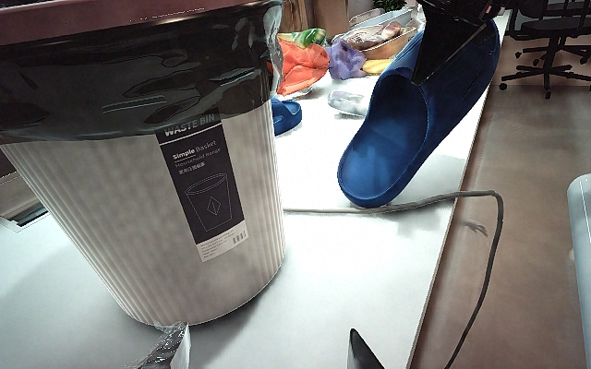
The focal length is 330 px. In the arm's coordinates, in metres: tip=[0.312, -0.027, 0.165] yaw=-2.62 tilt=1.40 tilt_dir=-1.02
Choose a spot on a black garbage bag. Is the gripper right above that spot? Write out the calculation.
Black garbage bag: pixel (182, 88)
Spot straight below the gripper: below the image
Error right in the image ≈ -0.045 m
Error up in the image ≈ 0.116 m
Image right, in the arm's axes = (cos(yaw), sin(yaw)) = (cos(-2.62), sin(-2.62)) = (-0.867, -0.498)
Image up, in the arm's axes = (-sin(yaw), cos(yaw)) = (0.498, -0.867)
Move = error right × image right + error up × image up = -0.045 × (-0.867, -0.498) + 0.116 × (0.498, -0.867) = (0.097, -0.078) m
Target = tip + move = (0.312, -0.027) + (0.097, -0.078) = (0.409, -0.105) m
Distance to move = √(0.097² + (-0.078)²) = 0.124 m
Lined up (within 0.02 m)? 0.124 ≥ 0.02, so no
